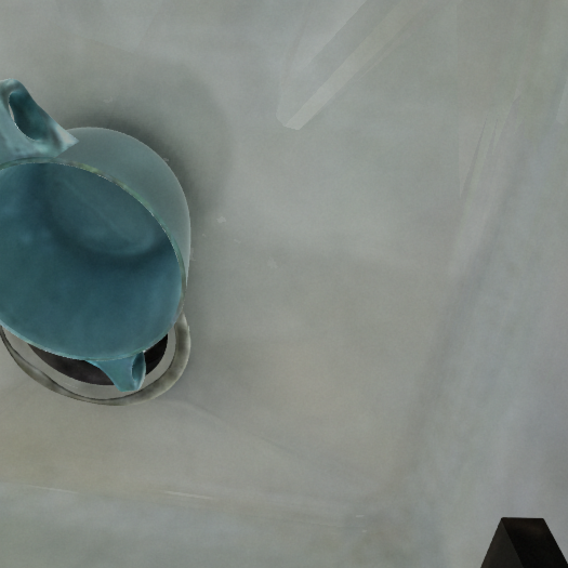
[request] How far away along the pointing direction is the blue cup near (120, 225) from the gripper fingertips?
[A] 21.6 cm [B] 12.5 cm
[reply] A
[request] how far forward along the gripper's pointing direction is the spot at pixel (385, 234) relative to the finger tips
[A] 19.9 cm [B] 34.7 cm
[reply] A
